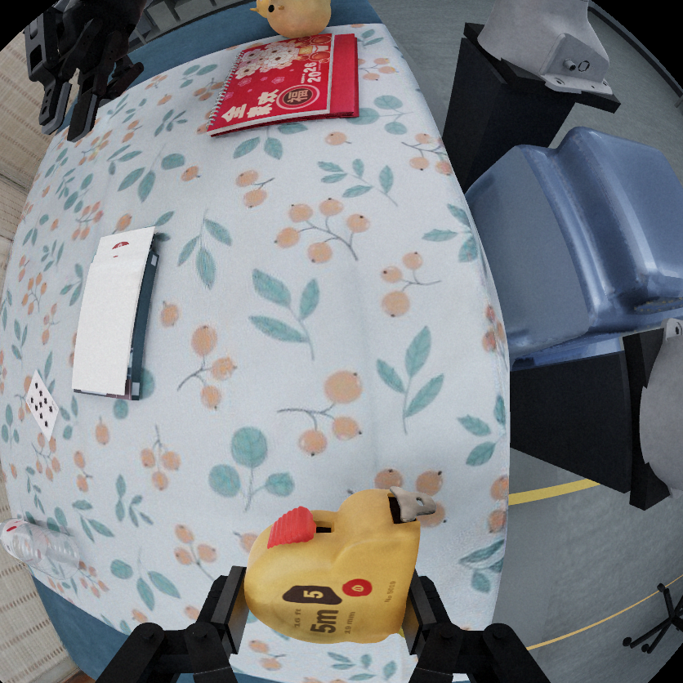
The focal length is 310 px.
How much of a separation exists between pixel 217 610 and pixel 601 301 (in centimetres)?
41.6

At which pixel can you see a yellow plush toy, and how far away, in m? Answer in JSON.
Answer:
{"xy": [303, 16], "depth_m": 0.257}

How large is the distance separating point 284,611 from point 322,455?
5.66 inches

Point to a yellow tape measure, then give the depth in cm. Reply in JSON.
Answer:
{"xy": [359, 601], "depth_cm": 8.7}

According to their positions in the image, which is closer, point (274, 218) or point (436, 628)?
point (436, 628)

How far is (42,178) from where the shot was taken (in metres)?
0.35

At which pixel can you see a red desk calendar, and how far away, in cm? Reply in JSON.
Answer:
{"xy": [310, 78], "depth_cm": 27.6}

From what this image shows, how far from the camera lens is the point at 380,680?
0.18 metres

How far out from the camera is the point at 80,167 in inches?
12.93

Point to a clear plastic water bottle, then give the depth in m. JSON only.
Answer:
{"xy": [42, 555], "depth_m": 0.172}

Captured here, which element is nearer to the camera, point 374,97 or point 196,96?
point 374,97

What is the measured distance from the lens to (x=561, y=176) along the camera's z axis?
28.8 cm

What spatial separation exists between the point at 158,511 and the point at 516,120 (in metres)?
0.69

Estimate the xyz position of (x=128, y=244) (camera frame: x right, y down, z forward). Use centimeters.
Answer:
(-21.7, -10.5, 26.0)

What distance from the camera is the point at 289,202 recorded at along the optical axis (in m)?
0.27

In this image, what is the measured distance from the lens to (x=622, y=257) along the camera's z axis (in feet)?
0.76

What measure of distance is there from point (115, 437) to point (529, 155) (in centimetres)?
59.2

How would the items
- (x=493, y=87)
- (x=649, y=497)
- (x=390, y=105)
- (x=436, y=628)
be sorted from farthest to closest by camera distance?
(x=493, y=87) → (x=390, y=105) → (x=649, y=497) → (x=436, y=628)

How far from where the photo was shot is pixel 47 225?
0.32 metres

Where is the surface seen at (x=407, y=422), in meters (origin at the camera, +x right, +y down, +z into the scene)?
(0.050, 0.061, 0.226)

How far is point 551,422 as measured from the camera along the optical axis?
0.35m
